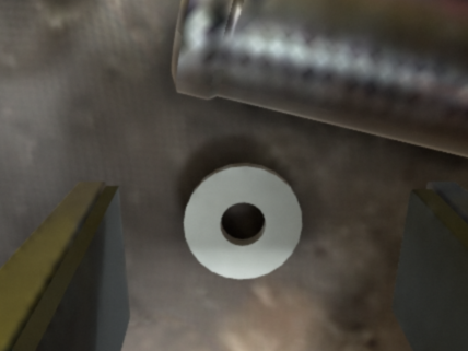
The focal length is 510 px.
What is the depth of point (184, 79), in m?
0.09
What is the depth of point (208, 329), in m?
0.13
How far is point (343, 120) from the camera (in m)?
0.10
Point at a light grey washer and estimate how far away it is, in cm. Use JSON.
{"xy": [201, 203], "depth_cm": 11.3}
